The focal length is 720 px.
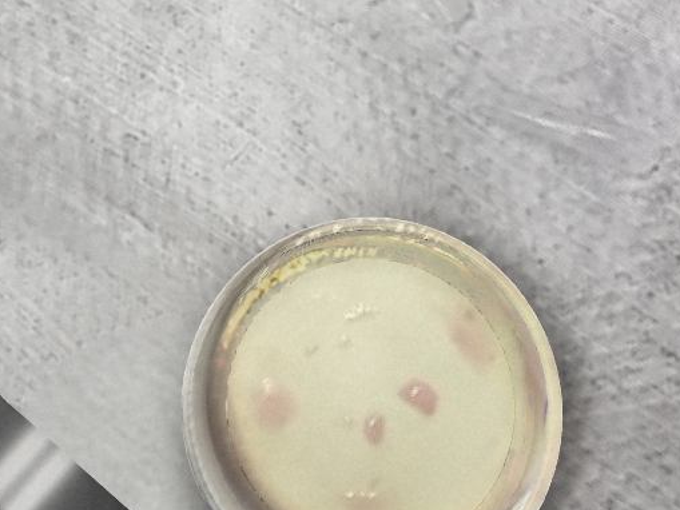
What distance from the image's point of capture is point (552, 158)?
0.465ft

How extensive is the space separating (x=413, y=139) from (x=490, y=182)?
0.017 meters

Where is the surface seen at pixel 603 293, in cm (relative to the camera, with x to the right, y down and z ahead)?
(5.0, 0.7, 13.7)

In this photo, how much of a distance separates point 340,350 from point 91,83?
74mm

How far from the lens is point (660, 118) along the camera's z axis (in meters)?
0.143

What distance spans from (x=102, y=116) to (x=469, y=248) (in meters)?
0.077

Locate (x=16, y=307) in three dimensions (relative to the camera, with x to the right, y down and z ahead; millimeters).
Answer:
(-62, 10, 138)

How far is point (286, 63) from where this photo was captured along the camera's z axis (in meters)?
0.146

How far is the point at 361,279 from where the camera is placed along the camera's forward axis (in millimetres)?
131

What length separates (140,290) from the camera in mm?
138

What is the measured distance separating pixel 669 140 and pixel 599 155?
1.4cm

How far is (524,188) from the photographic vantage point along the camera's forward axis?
0.461 ft

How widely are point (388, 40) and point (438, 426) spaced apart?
76mm

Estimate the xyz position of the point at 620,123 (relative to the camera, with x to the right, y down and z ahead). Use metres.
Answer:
(0.055, -0.026, 0.143)

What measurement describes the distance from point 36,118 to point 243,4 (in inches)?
1.88

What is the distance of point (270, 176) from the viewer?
0.141 metres

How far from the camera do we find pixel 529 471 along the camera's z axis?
0.122m

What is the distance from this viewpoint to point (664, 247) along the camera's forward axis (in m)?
0.138

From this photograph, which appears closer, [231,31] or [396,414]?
[396,414]

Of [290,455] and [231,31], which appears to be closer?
[290,455]
